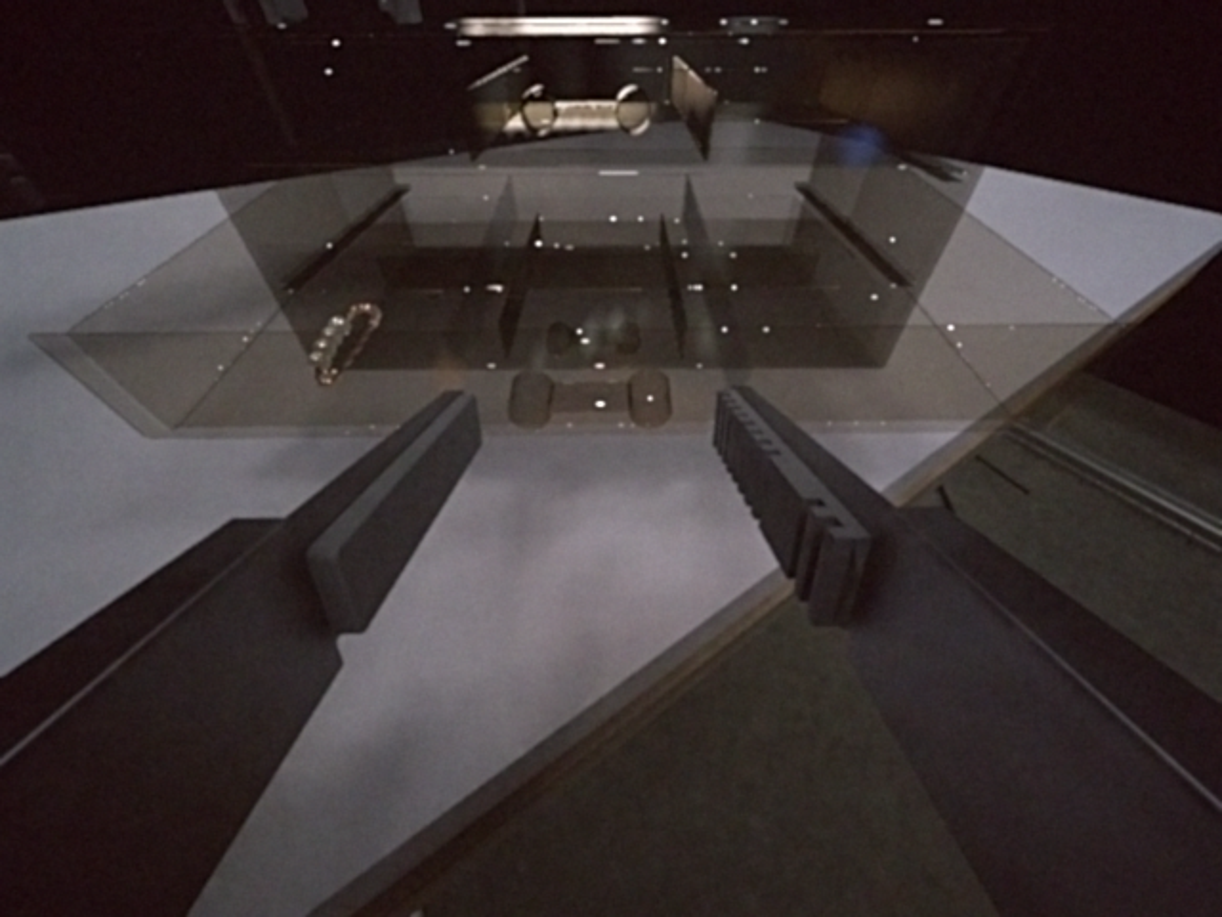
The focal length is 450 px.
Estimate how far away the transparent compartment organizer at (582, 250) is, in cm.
14.3
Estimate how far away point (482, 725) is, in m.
0.096
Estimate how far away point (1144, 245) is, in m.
0.277
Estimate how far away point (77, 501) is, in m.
0.139
